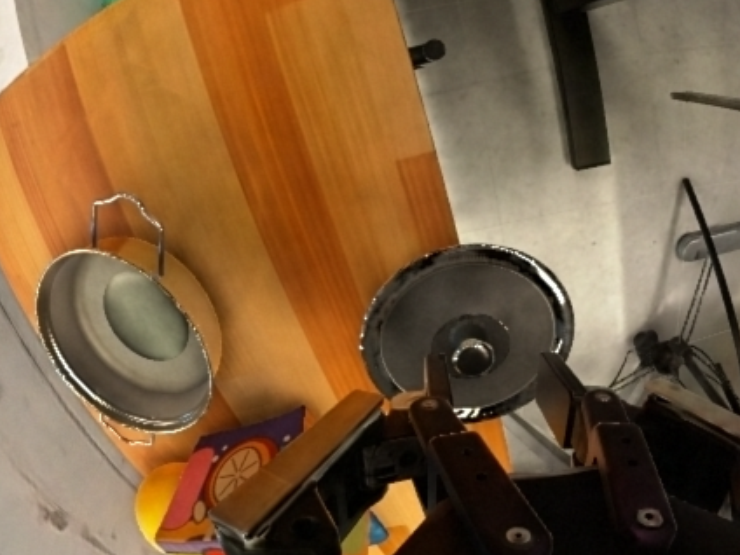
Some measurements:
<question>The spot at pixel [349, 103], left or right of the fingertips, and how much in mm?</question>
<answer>53 millimetres to the left</answer>
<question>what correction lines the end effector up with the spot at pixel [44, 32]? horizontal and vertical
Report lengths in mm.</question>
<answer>213 millimetres to the left, 163 millimetres up</answer>
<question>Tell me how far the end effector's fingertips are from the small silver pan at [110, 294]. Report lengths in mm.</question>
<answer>182 millimetres</answer>
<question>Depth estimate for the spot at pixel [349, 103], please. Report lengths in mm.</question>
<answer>146 millimetres</answer>
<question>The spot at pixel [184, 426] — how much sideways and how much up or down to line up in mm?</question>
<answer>139 millimetres to the left, 34 millimetres down</answer>
